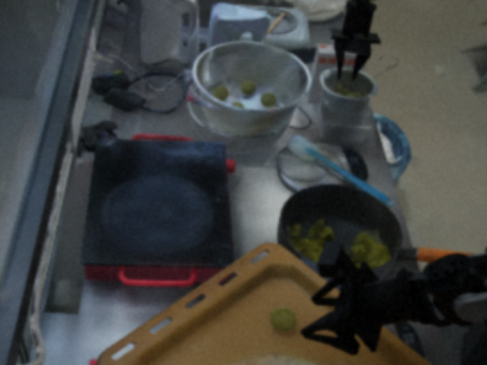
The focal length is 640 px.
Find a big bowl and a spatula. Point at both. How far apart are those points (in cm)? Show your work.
Big bowl: at (295, 80), depth ≈ 141.7 cm
Spatula: at (300, 144), depth ≈ 141.0 cm
Offset in the image plane ≈ 14.3 cm
Depth offset = 141.7 − 141.0 = 0.7 cm
Total distance = √(offset in the image plane² + depth offset²) = √(14.3² + 0.7²) = 14.3 cm
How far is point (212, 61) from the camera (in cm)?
143.7
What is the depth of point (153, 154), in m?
1.33
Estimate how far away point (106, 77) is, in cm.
154.9
